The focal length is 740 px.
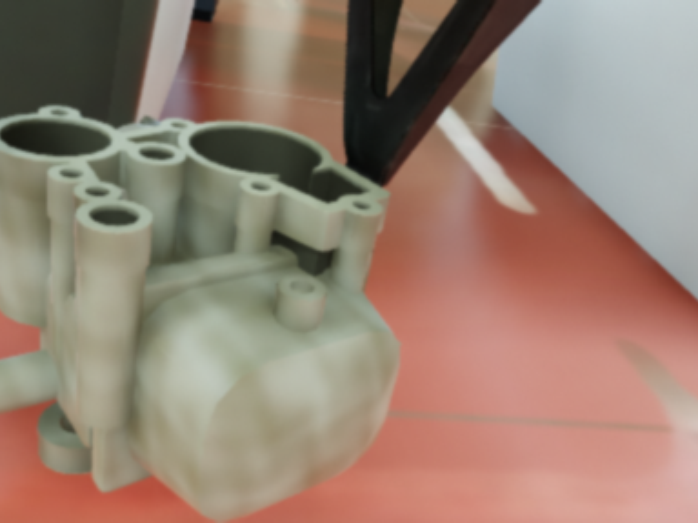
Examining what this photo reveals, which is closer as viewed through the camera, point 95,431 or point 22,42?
point 95,431

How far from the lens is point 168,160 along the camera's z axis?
0.508 ft

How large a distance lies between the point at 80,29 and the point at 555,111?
305mm

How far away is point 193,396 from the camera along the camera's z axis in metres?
0.133

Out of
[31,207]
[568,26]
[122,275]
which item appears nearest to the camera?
[122,275]

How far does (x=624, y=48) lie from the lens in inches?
14.31

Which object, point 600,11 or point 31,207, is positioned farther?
point 600,11

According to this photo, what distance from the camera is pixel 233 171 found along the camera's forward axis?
15.6 centimetres

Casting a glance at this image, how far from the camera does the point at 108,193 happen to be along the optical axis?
5.44 inches

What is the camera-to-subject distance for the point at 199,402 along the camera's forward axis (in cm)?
13.2

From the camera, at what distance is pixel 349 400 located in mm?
147

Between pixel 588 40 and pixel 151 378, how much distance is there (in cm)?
33.9

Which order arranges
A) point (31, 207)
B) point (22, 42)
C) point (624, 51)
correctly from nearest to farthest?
point (31, 207) < point (22, 42) < point (624, 51)

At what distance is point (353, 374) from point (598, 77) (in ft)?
0.987

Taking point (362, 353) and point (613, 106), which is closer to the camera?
point (362, 353)

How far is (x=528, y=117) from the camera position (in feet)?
1.570

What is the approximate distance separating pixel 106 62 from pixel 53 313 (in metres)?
0.096

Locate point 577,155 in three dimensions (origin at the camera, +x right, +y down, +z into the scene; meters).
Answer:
(0.128, -0.060, 0.415)

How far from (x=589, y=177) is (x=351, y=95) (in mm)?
257

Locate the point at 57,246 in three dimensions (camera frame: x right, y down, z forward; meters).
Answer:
(-0.058, -0.003, 0.145)

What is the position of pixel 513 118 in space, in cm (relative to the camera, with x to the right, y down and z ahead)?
(11.2, -9.7, 50.2)

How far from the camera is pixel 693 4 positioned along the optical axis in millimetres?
310

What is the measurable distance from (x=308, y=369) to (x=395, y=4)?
0.095m
